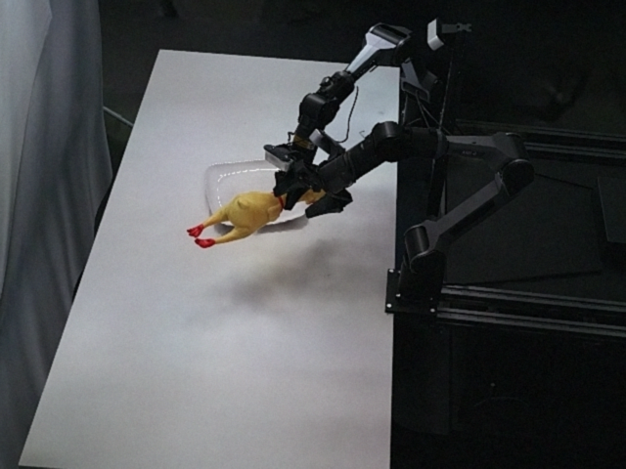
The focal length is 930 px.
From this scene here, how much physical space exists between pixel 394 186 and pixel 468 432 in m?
0.673

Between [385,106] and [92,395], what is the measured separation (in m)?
1.179

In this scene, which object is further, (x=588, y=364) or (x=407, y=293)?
(x=588, y=364)

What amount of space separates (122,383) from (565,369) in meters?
1.132

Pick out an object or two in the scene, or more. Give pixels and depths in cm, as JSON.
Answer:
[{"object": "yellow rubber chicken", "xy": [253, 206], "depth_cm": 197.2}]

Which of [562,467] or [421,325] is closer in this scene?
[562,467]

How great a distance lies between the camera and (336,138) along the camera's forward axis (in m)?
2.447

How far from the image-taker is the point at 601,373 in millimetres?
2340

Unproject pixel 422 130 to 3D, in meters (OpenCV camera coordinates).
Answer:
(0.203, -0.194, 1.732)

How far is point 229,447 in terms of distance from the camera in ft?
5.741

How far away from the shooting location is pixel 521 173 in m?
1.763

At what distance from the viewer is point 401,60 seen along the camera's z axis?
210.2 cm

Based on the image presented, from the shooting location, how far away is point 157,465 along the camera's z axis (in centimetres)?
171.7

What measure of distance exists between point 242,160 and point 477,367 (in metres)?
0.783

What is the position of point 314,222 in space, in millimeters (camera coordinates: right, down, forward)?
(3, -29, 2209)

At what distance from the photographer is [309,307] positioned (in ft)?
6.606

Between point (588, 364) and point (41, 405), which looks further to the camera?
point (588, 364)

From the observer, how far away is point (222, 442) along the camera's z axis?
175.9 cm
